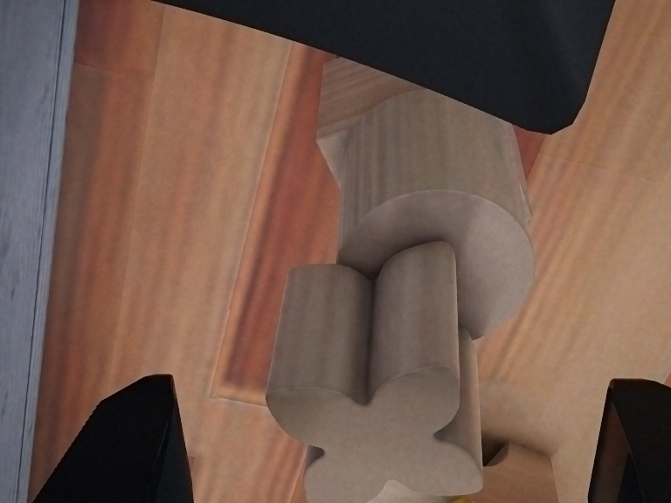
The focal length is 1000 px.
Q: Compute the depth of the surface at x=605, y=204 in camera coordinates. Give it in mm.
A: roughly 241 mm
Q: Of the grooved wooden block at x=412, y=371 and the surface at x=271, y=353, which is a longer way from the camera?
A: the surface at x=271, y=353
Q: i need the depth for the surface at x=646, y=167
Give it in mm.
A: roughly 235 mm
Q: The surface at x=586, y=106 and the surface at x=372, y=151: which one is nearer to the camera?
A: the surface at x=372, y=151
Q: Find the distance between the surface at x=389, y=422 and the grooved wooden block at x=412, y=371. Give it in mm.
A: roughly 9 mm
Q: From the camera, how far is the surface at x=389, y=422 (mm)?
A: roughly 126 mm
